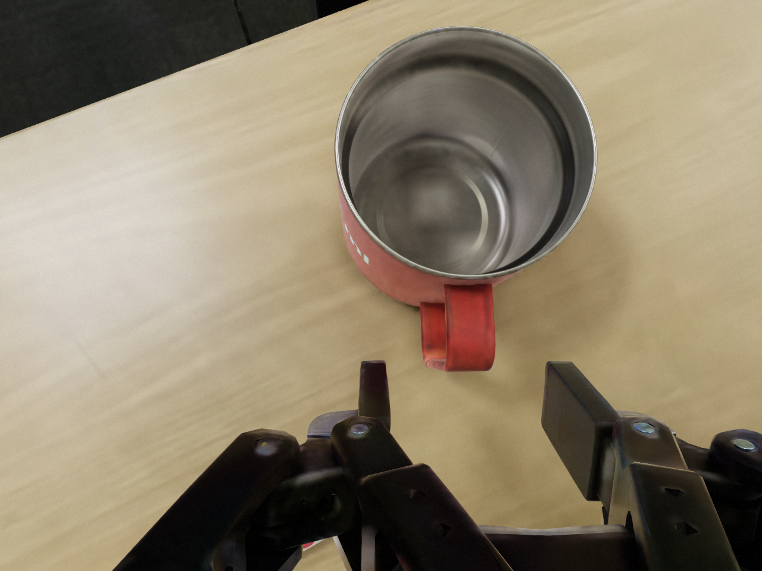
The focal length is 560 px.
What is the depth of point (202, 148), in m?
0.28
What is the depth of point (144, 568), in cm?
8.1
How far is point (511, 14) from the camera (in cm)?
29.1
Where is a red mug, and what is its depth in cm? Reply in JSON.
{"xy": [417, 187], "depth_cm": 26.5}
